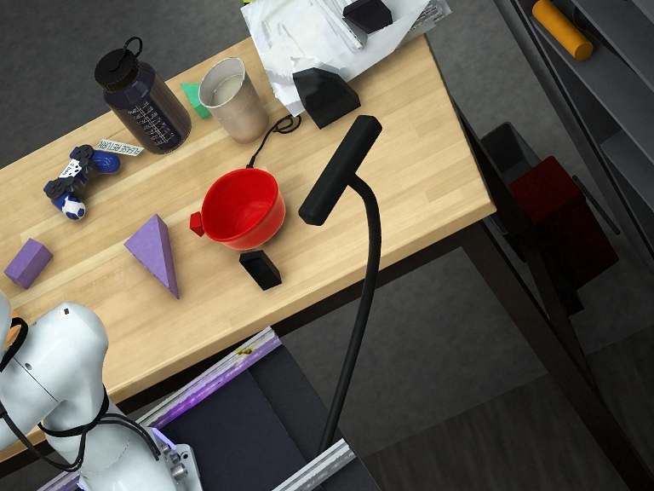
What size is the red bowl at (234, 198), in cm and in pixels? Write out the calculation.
True size: about 14.1 cm
Opposite edges: (220, 242), (269, 173)
Apparent size = sqrt((269 - 220)^2 + (242 - 173)^2) = 85 px
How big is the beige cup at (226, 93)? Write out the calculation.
True size: about 14.4 cm
Opposite edges: (213, 64), (250, 143)
Apparent size = sqrt((250 - 213)^2 + (143 - 64)^2) = 87 px
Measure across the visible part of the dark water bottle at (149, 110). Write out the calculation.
True size: about 9.8 cm
Opposite edges: (127, 129), (172, 92)
Apparent size = sqrt((172 - 127)^2 + (129 - 92)^2) = 58 px
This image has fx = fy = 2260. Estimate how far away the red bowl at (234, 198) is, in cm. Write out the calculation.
Depth = focal length * true size / apparent size = 2260 * 14.1 / 85 = 374.9 cm
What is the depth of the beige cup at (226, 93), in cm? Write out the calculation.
Depth = focal length * true size / apparent size = 2260 * 14.4 / 87 = 374.1 cm
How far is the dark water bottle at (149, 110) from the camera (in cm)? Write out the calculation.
Depth = focal length * true size / apparent size = 2260 * 9.8 / 58 = 381.9 cm
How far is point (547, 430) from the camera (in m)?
4.466
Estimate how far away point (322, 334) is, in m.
4.842
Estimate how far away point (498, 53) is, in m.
5.087
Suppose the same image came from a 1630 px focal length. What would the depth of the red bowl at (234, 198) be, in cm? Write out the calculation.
Depth = focal length * true size / apparent size = 1630 * 14.1 / 85 = 270.4 cm
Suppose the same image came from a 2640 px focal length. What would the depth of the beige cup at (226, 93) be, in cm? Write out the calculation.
Depth = focal length * true size / apparent size = 2640 * 14.4 / 87 = 437.0 cm
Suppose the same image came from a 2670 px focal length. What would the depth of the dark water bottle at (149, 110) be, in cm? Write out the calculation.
Depth = focal length * true size / apparent size = 2670 * 9.8 / 58 = 451.1 cm
